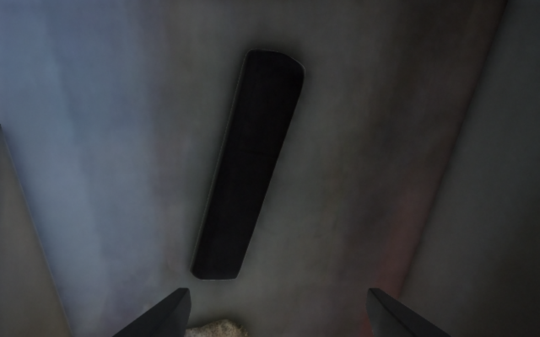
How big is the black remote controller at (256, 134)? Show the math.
Actual size ≈ 20.1 cm
Opposite edges: (219, 280), (278, 52)
Size in the image = √((278 - 219)² + (280 - 52)²) = 236 px
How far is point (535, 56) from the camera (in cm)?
24.6
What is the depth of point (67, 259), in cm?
22.7
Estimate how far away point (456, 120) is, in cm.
30.7
